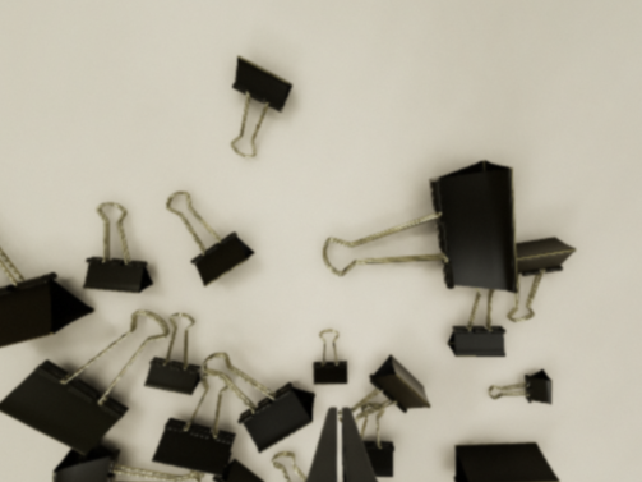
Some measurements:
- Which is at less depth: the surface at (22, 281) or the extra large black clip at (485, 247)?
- the extra large black clip at (485, 247)
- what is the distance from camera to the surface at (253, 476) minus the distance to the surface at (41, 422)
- 3.8 cm
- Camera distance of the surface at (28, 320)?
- 12.8 cm
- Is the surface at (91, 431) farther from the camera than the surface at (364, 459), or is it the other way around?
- the surface at (91, 431)
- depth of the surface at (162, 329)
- 14.4 cm
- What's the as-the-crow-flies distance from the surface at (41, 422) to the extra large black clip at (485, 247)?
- 24.2 cm
